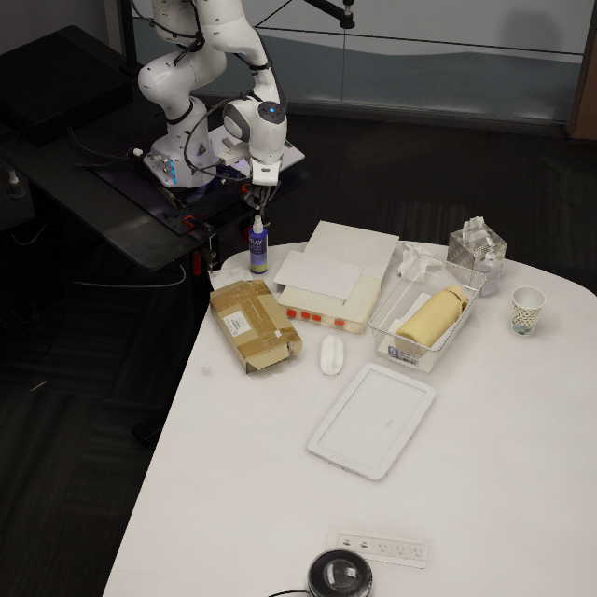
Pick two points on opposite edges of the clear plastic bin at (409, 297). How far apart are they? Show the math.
Real size: about 20.4 cm
Edge pixels: (392, 289), (457, 332)
Size in pixels = sqrt((457 - 392)^2 + (332 - 289)^2) = 78 px
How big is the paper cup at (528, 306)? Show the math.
Real size: about 13.1 cm
Edge pixels: (527, 335), (529, 286)
Size in pixels = sqrt((529 - 527)^2 + (335 - 286)^2) = 49 px
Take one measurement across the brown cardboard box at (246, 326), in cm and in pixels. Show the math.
Real size: about 16.7 cm
Edge pixels: (226, 339), (281, 307)
Size in pixels = sqrt((281 - 226)^2 + (339 - 307)^2) = 64 px
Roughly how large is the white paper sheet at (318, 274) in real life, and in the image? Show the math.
Real size: about 21.5 cm
Edge pixels: (281, 265), (355, 284)
Size in pixels = sqrt((355 - 281)^2 + (284 - 265)^2) = 76 px
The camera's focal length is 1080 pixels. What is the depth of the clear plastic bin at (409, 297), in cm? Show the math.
Distance = focal length * real size / size in pixels = 1080 * 20.4 / 78 = 282.5 cm
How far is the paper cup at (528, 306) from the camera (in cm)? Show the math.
Distance = focal length * real size / size in pixels = 1080 * 13.1 / 49 = 288.7 cm
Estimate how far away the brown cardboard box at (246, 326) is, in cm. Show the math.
Distance = focal length * real size / size in pixels = 1080 * 16.7 / 64 = 281.8 cm
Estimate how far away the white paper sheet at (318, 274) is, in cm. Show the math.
Distance = focal length * real size / size in pixels = 1080 * 21.5 / 76 = 305.5 cm
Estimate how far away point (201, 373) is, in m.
2.769
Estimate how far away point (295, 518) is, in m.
2.444
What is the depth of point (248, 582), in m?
2.321
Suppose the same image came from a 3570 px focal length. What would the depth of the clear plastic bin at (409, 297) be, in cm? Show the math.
Distance = focal length * real size / size in pixels = 3570 * 20.4 / 78 = 933.7 cm
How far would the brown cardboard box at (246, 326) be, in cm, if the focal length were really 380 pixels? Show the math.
Distance = focal length * real size / size in pixels = 380 * 16.7 / 64 = 99.2 cm
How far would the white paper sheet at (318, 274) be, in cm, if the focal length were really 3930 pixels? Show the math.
Distance = focal length * real size / size in pixels = 3930 * 21.5 / 76 = 1111.8 cm
